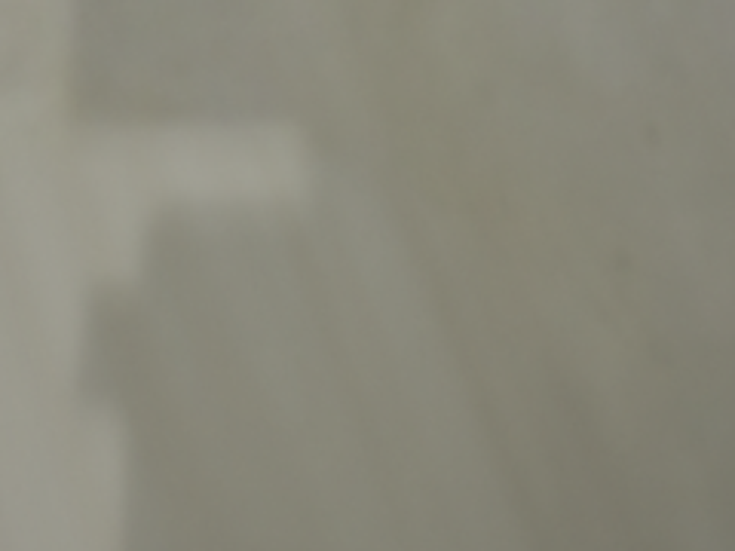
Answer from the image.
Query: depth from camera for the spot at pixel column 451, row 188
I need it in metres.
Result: 0.246 m
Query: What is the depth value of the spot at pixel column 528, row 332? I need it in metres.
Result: 0.238 m
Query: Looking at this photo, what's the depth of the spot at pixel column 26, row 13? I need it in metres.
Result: 0.257 m
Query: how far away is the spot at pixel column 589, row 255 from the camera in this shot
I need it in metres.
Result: 0.242 m
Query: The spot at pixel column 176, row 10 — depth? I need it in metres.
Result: 0.257 m
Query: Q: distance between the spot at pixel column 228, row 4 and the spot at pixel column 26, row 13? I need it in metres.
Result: 0.029 m
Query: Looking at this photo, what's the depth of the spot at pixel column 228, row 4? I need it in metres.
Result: 0.257 m
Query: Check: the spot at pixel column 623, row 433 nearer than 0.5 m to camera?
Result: yes
